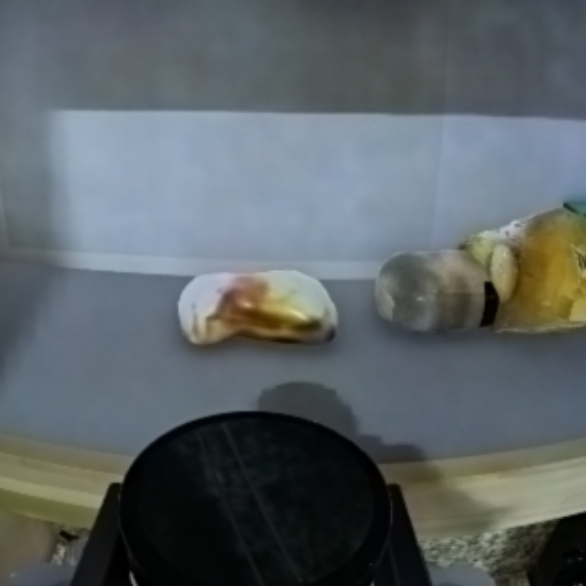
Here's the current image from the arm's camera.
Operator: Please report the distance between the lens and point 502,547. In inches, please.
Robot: 32.8
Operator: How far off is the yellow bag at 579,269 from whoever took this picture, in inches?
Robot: 15.2
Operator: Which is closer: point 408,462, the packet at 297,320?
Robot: point 408,462
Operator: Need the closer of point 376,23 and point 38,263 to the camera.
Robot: point 376,23
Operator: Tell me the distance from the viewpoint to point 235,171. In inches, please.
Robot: 19.6
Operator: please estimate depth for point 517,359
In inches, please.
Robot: 16.6
